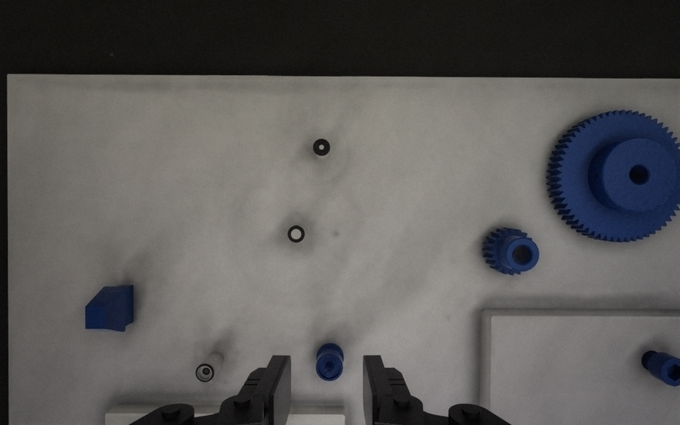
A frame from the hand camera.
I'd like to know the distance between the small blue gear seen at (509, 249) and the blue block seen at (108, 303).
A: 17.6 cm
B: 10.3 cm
A
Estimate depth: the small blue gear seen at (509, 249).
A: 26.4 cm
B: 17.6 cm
B
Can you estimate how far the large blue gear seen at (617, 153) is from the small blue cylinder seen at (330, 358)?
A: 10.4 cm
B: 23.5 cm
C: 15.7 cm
C
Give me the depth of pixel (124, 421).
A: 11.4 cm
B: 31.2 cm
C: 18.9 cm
C
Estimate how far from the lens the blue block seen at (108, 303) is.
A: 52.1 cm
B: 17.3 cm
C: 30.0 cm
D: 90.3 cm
B
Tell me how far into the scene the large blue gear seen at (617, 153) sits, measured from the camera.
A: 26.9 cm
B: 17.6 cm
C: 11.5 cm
B
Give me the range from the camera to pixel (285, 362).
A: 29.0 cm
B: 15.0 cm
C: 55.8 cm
B
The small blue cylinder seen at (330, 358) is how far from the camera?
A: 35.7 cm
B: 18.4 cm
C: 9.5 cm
B
